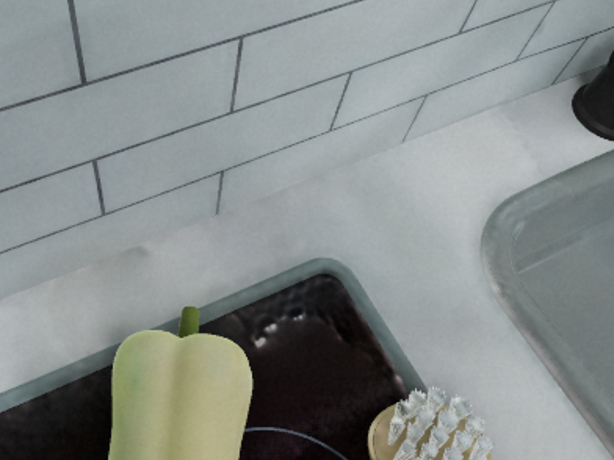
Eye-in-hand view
Input: the yellow brush at <428, 448> further than 40cm from cam
Format: JSON
Output: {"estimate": false}
Input: depth from camera for the yellow bell pepper at <157, 457>
In centimeters, please. Format: JSON
Output: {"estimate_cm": 19.3}
Input: What's the z-distance of the point at <519, 310> from the camera (centimeters)? Format: JSON
Output: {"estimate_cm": 28.5}
Input: Looking from the camera, how much further away is the point at <595, 179> than the point at <80, 384> (centimeters)? Format: JSON
Output: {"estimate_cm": 9.3}
